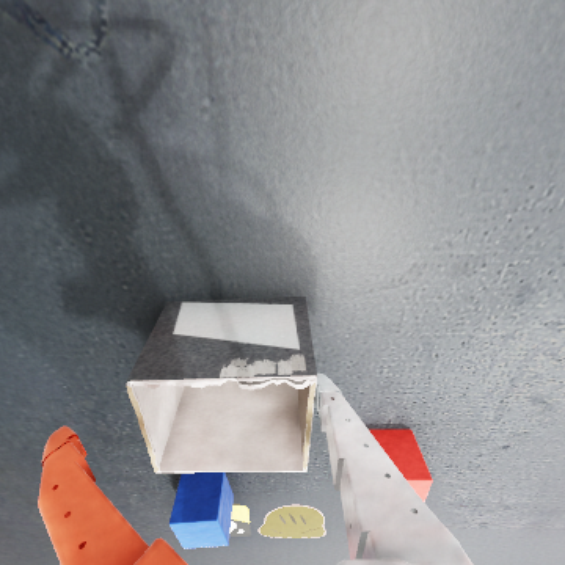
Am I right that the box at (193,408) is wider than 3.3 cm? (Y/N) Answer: Y
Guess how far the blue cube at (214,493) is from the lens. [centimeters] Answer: 19.6 cm
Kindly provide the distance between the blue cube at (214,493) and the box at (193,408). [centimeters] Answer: 8.1 cm
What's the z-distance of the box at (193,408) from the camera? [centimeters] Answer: 15.2 cm
